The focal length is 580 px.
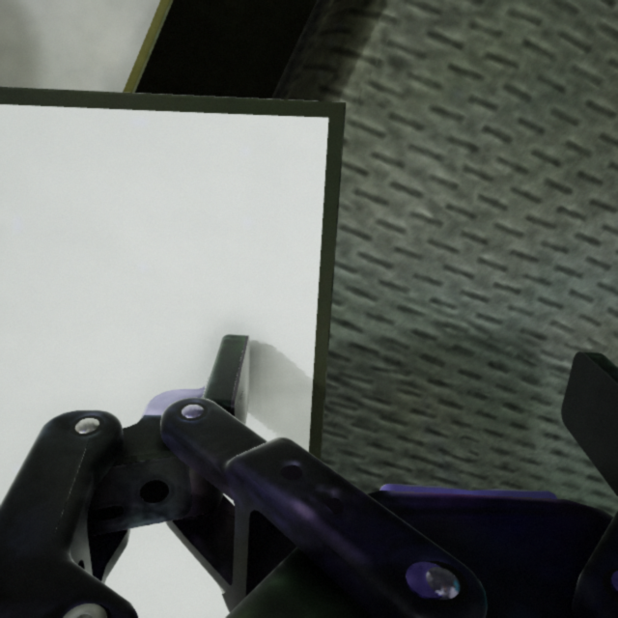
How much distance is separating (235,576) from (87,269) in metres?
0.082

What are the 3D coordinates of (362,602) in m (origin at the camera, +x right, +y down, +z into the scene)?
(0.007, 0.037, 0.074)

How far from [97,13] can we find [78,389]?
0.128m

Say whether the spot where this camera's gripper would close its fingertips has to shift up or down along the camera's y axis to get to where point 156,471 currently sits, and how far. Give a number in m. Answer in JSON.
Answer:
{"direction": "down", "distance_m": 0.018}

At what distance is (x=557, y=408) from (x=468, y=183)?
152 mm

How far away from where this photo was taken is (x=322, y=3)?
34.8 cm

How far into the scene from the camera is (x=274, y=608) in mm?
74

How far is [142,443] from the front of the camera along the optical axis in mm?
111

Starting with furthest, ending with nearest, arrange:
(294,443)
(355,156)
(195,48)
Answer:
(195,48) > (355,156) > (294,443)

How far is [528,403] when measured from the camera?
1.091 ft

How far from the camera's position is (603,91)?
10.03 inches

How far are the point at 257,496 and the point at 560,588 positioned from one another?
4.4 cm

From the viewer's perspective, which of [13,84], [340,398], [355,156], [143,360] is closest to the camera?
[143,360]

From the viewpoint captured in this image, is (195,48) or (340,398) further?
(195,48)

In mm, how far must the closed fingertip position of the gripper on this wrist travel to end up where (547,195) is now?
145

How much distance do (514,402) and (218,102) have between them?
0.259 meters

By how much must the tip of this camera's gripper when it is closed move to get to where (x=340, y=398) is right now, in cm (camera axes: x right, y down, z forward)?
(-1.0, 3.6, 14.5)

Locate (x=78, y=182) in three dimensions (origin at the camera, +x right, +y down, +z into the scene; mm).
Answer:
(-53, -29, 135)

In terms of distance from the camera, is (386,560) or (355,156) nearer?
(386,560)

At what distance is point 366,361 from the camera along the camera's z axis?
1.007 ft

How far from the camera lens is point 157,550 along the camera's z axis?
0.181 metres

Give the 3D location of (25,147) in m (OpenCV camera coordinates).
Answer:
(-0.063, -0.036, 0.131)

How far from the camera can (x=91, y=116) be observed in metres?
0.131

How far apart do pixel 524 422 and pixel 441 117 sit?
183 millimetres

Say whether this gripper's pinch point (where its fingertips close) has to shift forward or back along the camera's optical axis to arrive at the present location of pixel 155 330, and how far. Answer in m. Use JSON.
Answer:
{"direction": "back", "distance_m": 0.019}

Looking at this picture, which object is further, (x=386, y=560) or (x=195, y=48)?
(x=195, y=48)

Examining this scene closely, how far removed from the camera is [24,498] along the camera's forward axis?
0.088 m
